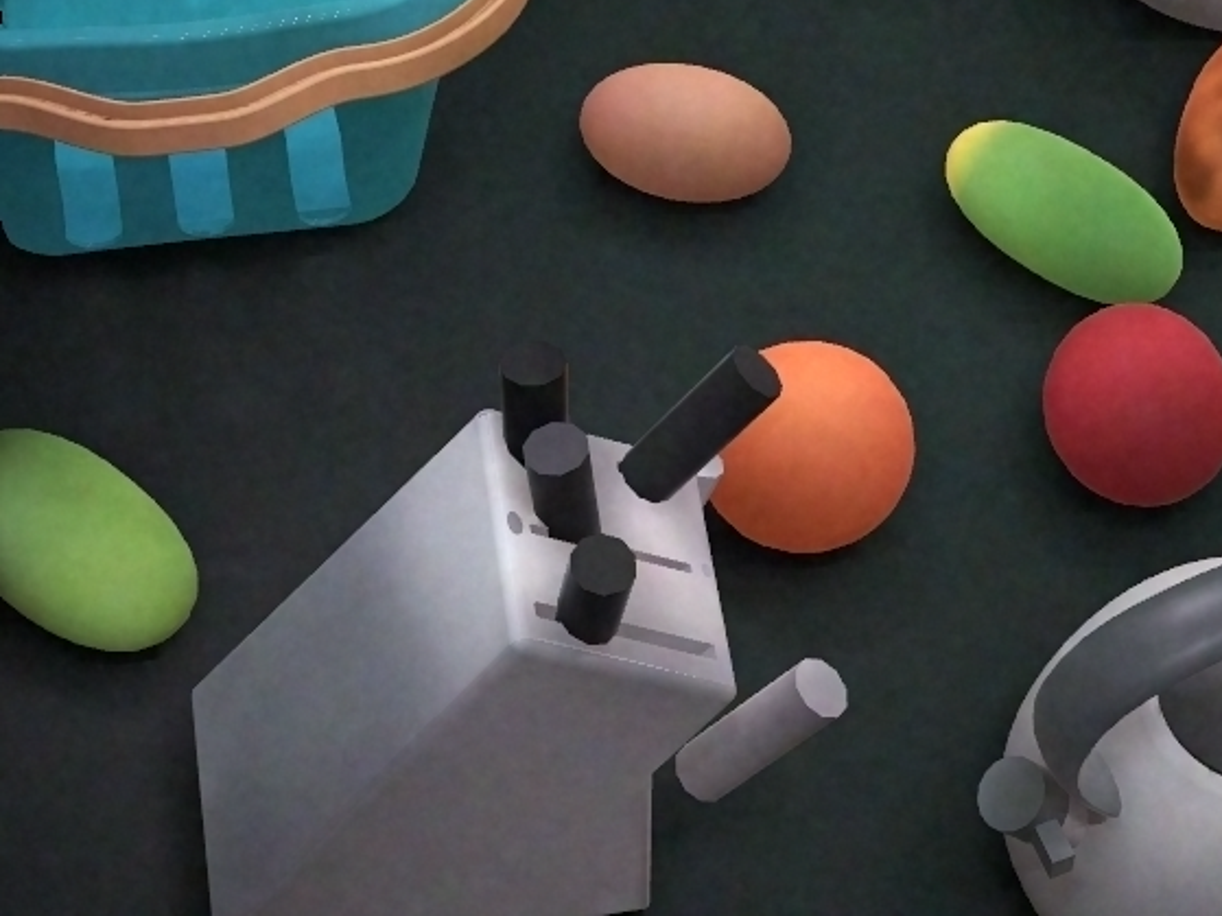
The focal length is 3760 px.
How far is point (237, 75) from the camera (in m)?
0.97
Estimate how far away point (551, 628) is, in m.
0.85
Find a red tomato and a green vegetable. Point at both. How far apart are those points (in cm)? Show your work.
Red tomato: pixel (1170, 409), depth ≈ 100.2 cm
Green vegetable: pixel (1111, 219), depth ≈ 105.2 cm
Difference in the image plane ≈ 5.4 cm
Depth difference = 105.2 - 100.2 = 5.0 cm
Total distance = sqrt(difference in the image plane^2 + depth difference^2) = sqrt(5.4^2 + 5.0^2) = 7.4 cm
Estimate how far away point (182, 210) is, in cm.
108.1
